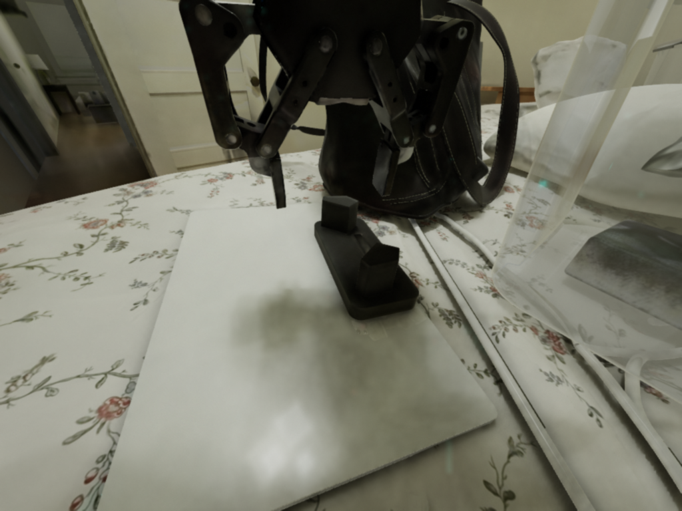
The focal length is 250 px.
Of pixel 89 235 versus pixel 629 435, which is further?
pixel 89 235

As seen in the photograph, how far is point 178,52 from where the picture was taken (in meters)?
1.237

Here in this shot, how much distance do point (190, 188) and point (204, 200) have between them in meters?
0.042

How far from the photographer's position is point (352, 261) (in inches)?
9.12

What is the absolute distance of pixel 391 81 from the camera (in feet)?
0.438

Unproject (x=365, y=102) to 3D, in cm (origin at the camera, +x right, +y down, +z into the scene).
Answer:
(1.4, -8.8, 14.4)

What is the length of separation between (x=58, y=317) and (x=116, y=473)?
140mm

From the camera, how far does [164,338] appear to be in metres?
0.171

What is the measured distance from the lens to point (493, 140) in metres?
0.522

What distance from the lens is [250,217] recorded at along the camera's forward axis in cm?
31.3

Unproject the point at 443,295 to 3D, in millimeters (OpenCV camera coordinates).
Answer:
(97, 38, 237)

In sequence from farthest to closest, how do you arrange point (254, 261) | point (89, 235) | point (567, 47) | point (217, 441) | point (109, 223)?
point (567, 47)
point (109, 223)
point (89, 235)
point (254, 261)
point (217, 441)

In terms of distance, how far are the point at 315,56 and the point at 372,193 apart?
21.9cm

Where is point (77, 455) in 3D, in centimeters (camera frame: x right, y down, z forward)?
(-13.0, 9.9, 12.4)

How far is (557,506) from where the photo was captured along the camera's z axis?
12.2 cm

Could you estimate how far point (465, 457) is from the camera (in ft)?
0.437

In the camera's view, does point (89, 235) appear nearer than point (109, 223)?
Yes

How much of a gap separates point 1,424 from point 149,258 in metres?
0.146

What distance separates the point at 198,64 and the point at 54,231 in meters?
0.287

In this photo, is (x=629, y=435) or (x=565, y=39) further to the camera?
(x=565, y=39)

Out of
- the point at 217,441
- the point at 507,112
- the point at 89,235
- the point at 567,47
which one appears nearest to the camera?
the point at 217,441

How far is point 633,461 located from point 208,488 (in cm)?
22.8

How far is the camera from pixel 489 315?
0.706ft
